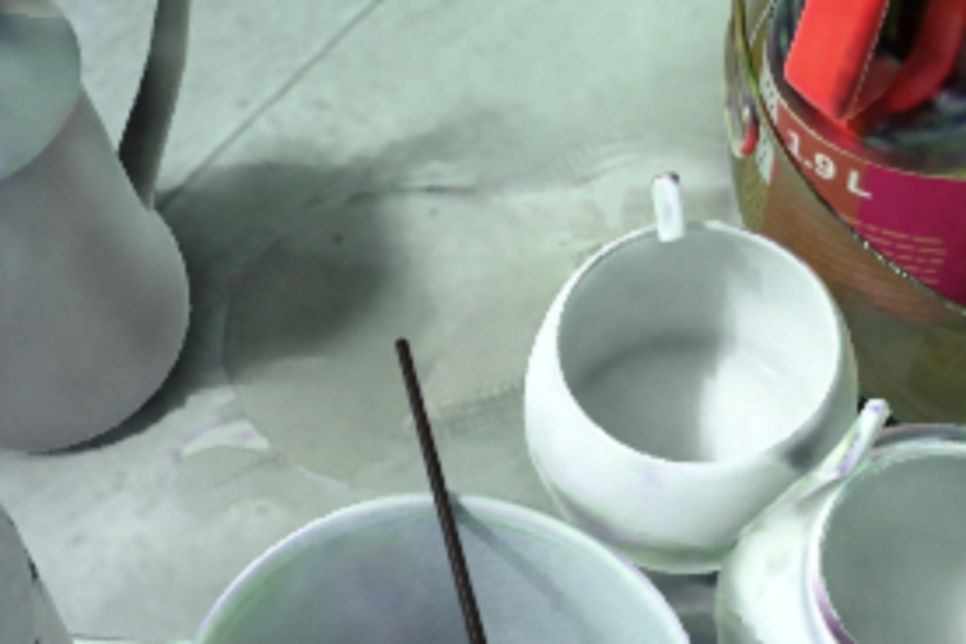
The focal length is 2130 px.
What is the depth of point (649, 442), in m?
0.74
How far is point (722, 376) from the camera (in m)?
0.75
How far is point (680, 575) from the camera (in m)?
0.72
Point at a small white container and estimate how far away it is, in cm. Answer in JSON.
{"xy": [670, 334], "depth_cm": 75.5}
